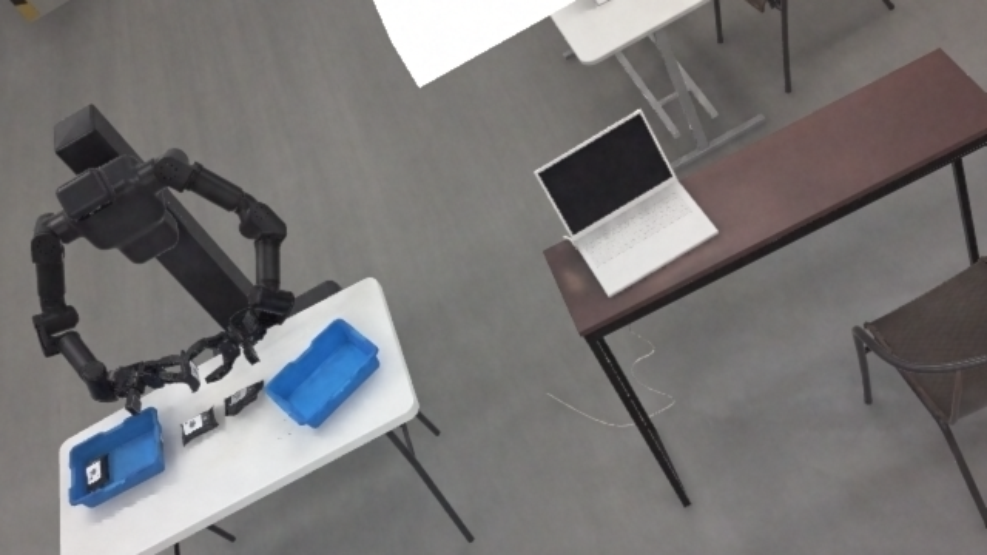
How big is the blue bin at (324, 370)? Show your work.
Physical span ≈ 32.1 cm
Opposite edges: (285, 412), (364, 336)
Apparent span = √((364 − 285)² + (412 − 336)²) = 110 px
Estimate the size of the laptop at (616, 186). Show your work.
Physical span ≈ 38.9 cm
Opposite edges: (588, 140), (663, 264)
Apparent span = √((663 − 588)² + (264 − 140)²) = 145 px
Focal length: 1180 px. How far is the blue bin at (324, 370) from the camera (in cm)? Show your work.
Distance = focal length × physical span / apparent span = 1180 × 32.1 / 110 = 344.3 cm
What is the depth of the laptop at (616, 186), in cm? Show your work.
Distance = focal length × physical span / apparent span = 1180 × 38.9 / 145 = 316.6 cm
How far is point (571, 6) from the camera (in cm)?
430.3
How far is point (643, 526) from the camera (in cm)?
371.3
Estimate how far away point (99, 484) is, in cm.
367.0
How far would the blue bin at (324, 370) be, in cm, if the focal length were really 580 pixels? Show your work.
Distance = focal length × physical span / apparent span = 580 × 32.1 / 110 = 169.3 cm
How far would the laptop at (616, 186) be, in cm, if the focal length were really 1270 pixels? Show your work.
Distance = focal length × physical span / apparent span = 1270 × 38.9 / 145 = 340.7 cm
